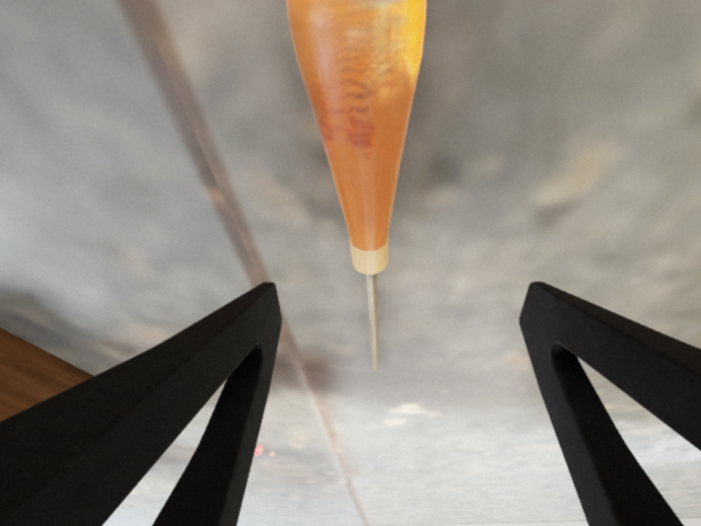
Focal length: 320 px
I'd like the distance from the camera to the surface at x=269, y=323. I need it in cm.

About 7.9 centimeters from the camera.

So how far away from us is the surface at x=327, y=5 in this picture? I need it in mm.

About 58 millimeters.

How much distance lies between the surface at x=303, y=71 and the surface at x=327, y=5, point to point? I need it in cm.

approx 1.8 centimeters

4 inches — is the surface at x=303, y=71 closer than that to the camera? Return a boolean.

true

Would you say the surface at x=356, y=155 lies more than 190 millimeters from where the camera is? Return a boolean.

false

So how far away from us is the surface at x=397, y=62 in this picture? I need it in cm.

About 6.6 centimeters from the camera.

